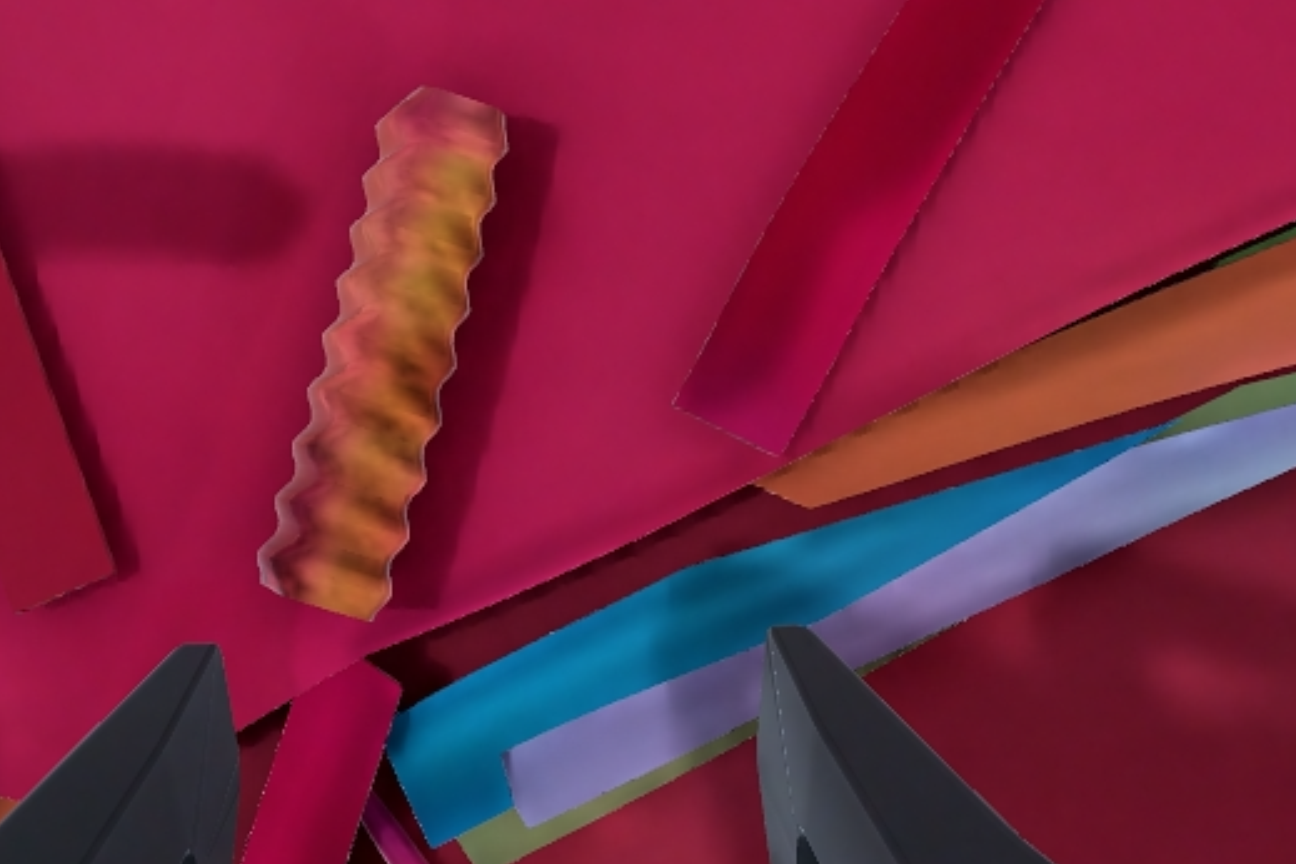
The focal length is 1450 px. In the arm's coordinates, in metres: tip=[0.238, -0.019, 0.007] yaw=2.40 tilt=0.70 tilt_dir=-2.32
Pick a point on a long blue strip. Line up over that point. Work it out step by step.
Long blue strip: pixel (448, 755)
Where the gripper would land: (507, 643)
Error right in the image ≈ -0.008 m
Error up in the image ≈ -0.012 m
Image right, in the arm's axes = (cos(yaw), sin(yaw)) = (cos(2.40), sin(2.40)) = (-0.737, 0.675)
Image up, in the arm's axes = (-sin(yaw), cos(yaw)) = (-0.675, -0.737)
Move = error right × image right + error up × image up = -0.008 × (-0.737, 0.675) + (-0.012) × (-0.675, -0.737) = (0.014, 0.003) m
Goal = tip + move = (0.238, -0.019) + (0.014, 0.003) = (0.252, -0.016) m
Length of the move = √(0.014² + 0.003²) = 0.014 m
Lined up to begin with (within 0.02 m)? 0.014 < 0.02, so yes
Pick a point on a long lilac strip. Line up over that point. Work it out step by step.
Long lilac strip: pixel (1047, 535)
Where the gripper would land: (507, 643)
Error right in the image ≈ 0.068 m
Error up in the image ≈ 0.011 m
Image right, in the arm's axes = (cos(yaw), sin(yaw)) = (cos(2.40), sin(2.40)) = (-0.737, 0.675)
Image up, in the arm's axes = (-sin(yaw), cos(yaw)) = (-0.675, -0.737)
Move = error right × image right + error up × image up = 0.068 × (-0.737, 0.675) + 0.011 × (-0.675, -0.737) = (-0.058, 0.038) m
Goal = tip + move = (0.238, -0.019) + (-0.058, 0.038) = (0.180, 0.019) m
Length of the move = √((-0.058)² + 0.038²) = 0.069 m
Lined up to begin with (within 0.02 m)? 0.069 ≥ 0.02, so no
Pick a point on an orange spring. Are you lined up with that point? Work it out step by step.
Orange spring: pixel (343, 563)
Where the gripper would land: (507, 643)
Error right in the image ≈ -0.018 m
Error up in the image ≈ 0.011 m
Image right, in the arm's axes = (cos(yaw), sin(yaw)) = (cos(2.40), sin(2.40)) = (-0.737, 0.675)
Image up, in the arm's axes = (-sin(yaw), cos(yaw)) = (-0.675, -0.737)
Move = error right × image right + error up × image up = -0.018 × (-0.737, 0.675) + 0.011 × (-0.675, -0.737) = (0.006, -0.020) m
Goal = tip + move = (0.238, -0.019) + (0.006, -0.020) = (0.244, -0.039) m
Length of the move = √(0.006² + (-0.020)²) = 0.021 m
Lined up (within 0.02 m)? 0.021 ≥ 0.02, so no
